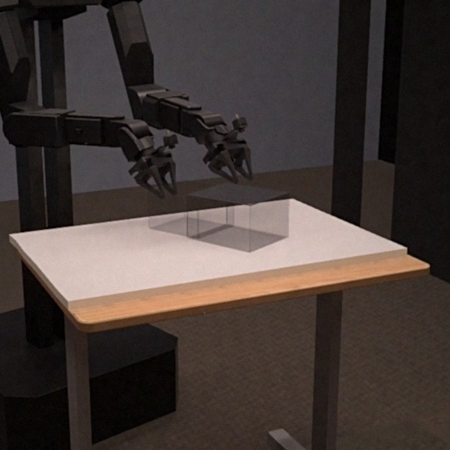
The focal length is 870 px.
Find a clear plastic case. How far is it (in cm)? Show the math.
Location: (223, 226)
Opposite edges: (186, 209), (288, 225)
Apparent size = √((288 − 186)² + (225 − 209)²) = 103 px
Real size ≈ 24.2 cm
Distance = focal length × real size ÷ apparent size = 870 × 24.2 ÷ 103 = 204.4 cm
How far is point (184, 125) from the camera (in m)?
2.169
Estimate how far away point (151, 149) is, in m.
2.080
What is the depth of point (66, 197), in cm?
258.8
